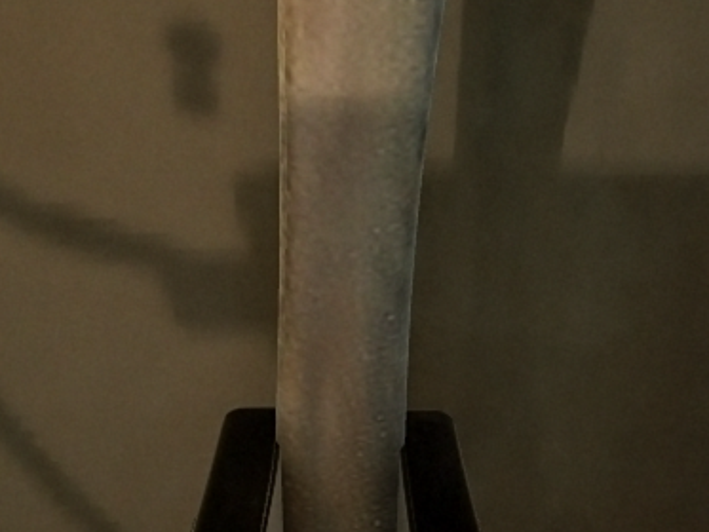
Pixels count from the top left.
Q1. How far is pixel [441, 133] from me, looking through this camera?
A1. Approximately 15.5cm

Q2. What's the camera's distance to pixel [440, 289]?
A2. Approximately 16.9cm

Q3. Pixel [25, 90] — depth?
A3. Approximately 14.3cm

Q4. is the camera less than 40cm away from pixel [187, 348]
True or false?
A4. True

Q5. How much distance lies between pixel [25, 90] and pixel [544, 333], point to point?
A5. Approximately 9.9cm

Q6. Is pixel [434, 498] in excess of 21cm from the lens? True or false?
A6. False

